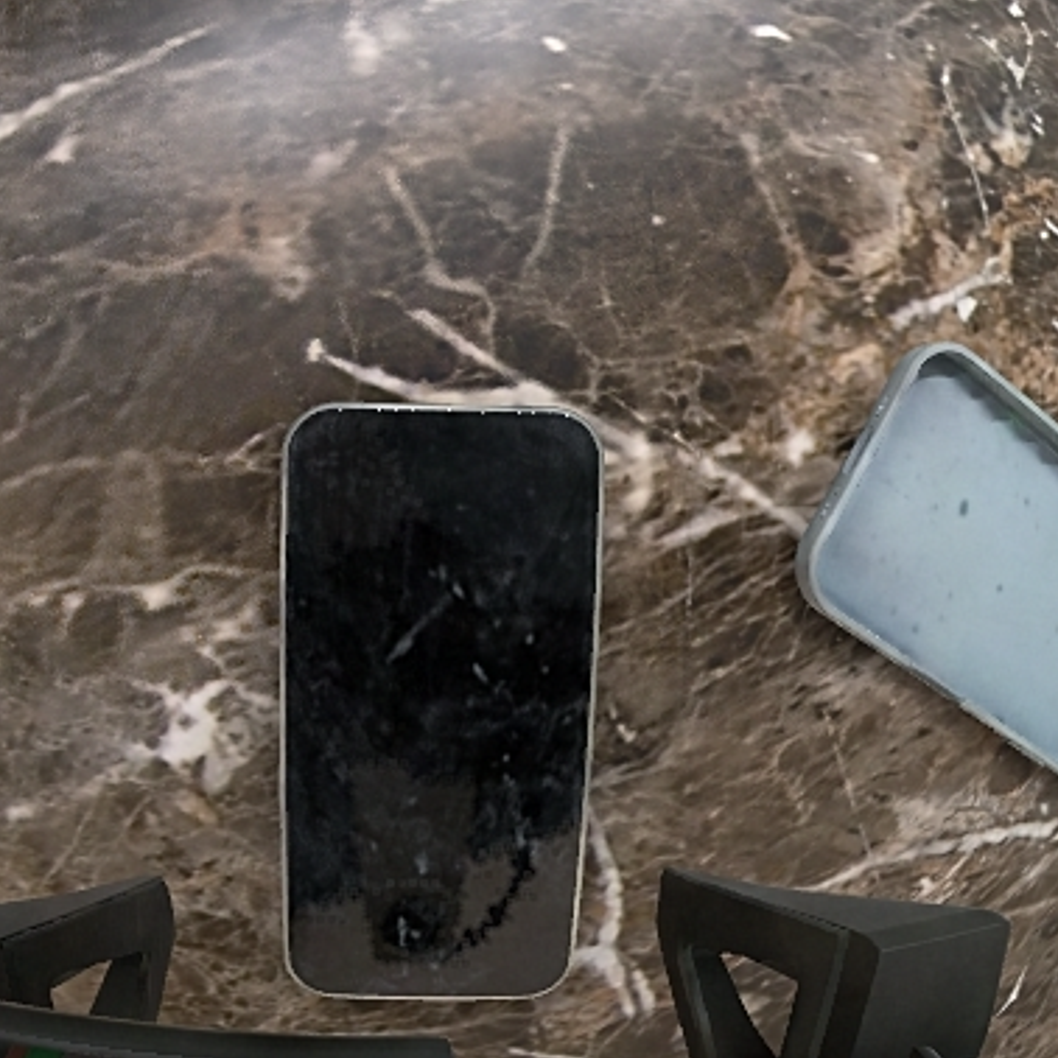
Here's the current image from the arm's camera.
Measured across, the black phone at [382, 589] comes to 7 cm.
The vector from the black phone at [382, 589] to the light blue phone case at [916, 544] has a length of 13 cm.
